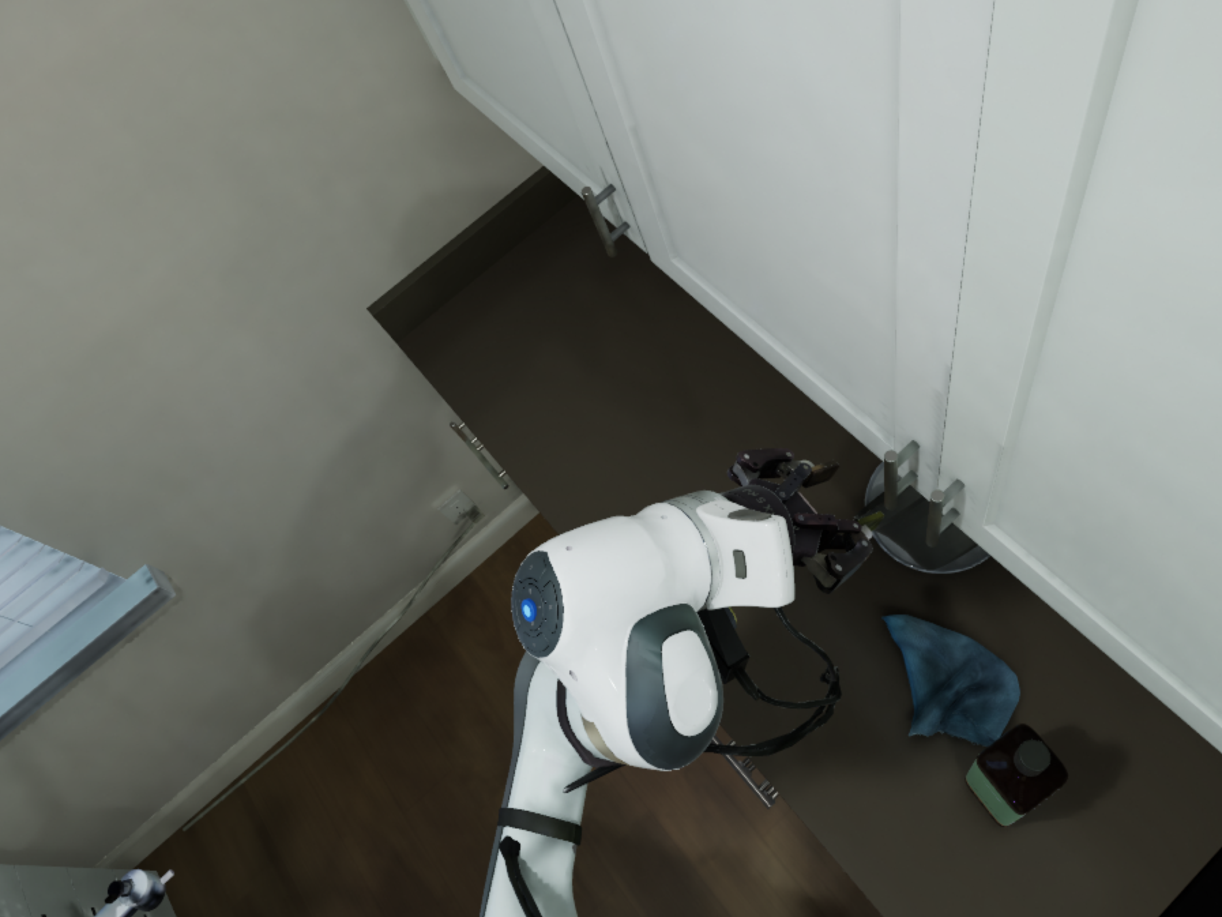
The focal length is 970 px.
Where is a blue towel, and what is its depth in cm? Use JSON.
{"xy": [963, 706], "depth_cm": 129.3}
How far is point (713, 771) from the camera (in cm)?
218.8
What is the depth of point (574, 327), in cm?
174.3
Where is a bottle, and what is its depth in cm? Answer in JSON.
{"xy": [1006, 789], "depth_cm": 103.5}
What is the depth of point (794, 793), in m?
1.299
